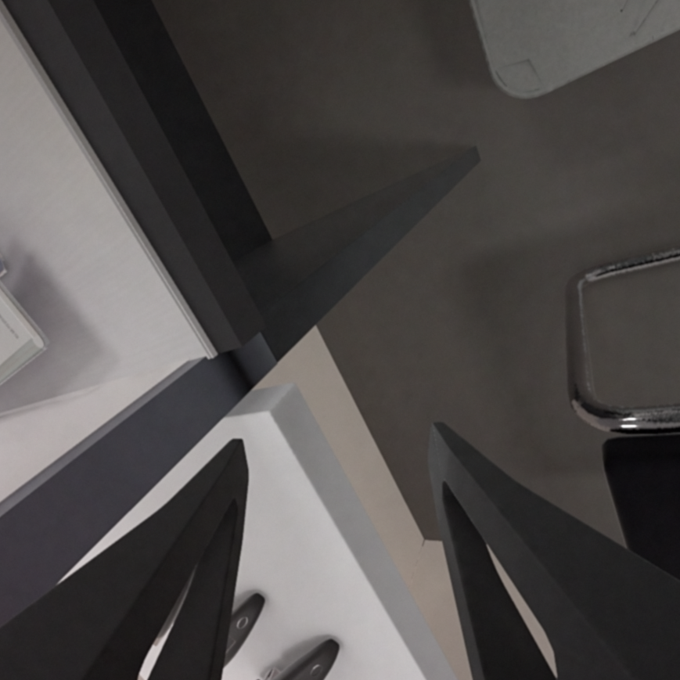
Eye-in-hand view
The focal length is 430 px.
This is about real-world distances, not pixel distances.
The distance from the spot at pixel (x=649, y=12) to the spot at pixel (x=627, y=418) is 40.8 cm.
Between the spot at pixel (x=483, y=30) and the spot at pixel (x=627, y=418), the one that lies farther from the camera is the spot at pixel (x=483, y=30).
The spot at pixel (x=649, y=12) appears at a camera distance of 43.6 cm.
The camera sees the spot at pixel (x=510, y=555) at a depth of 6.6 cm.
